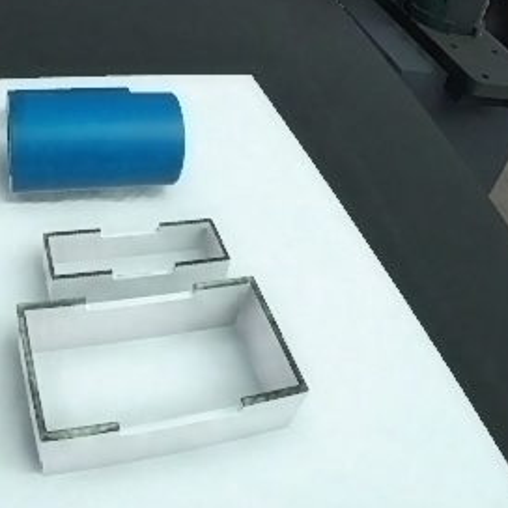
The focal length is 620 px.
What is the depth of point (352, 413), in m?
0.16
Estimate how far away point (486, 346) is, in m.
0.20
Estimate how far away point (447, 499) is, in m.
0.14
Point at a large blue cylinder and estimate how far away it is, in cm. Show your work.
Pixel: (64, 150)
Edges: (7, 144), (184, 140)
Span in the image = sqrt((184 - 7)**2 + (144 - 140)**2) = 177 px
True span ~ 5.9 cm
Distance = focal length * true span / span in the image = 620 * 5.9 / 177 = 20.7 cm
